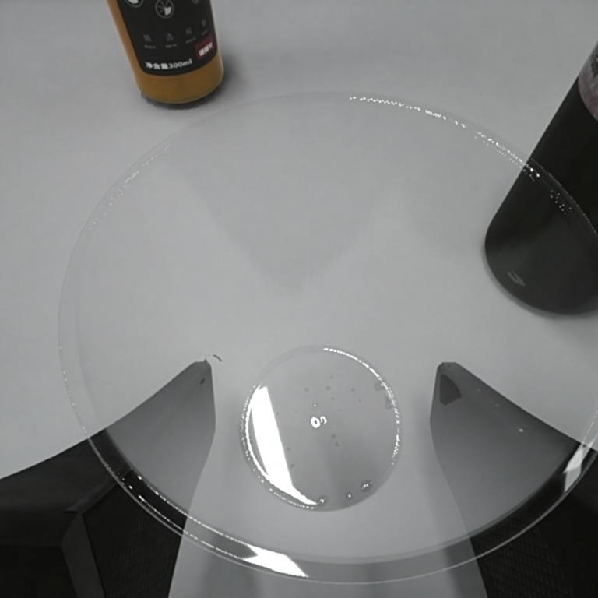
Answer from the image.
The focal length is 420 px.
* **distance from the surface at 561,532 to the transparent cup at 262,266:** 8.1 centimeters
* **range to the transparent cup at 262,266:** 11.0 centimeters
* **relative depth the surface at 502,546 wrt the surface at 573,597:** 2.1 centimeters
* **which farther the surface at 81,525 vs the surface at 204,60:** the surface at 204,60
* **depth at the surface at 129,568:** 6.8 centimeters
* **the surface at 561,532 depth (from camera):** 6.0 centimeters
